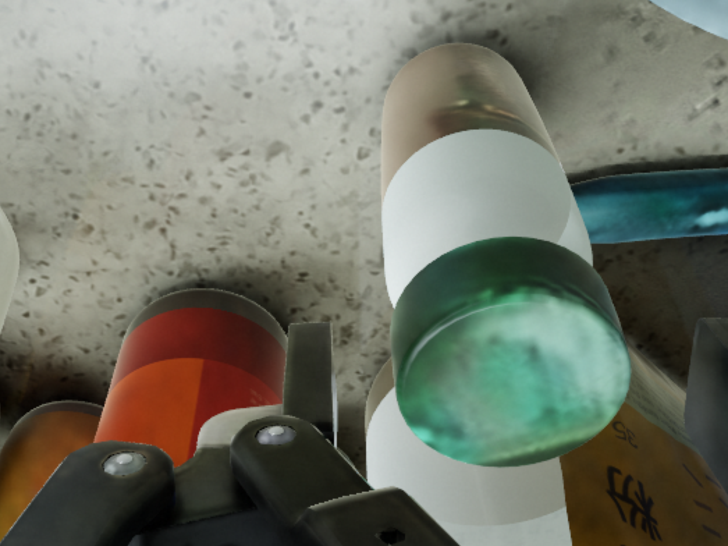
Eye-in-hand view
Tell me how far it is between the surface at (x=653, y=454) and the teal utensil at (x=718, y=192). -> 2.9 in
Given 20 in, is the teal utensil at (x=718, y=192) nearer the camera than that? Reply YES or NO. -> YES
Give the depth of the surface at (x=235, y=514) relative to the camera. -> 4.5 in
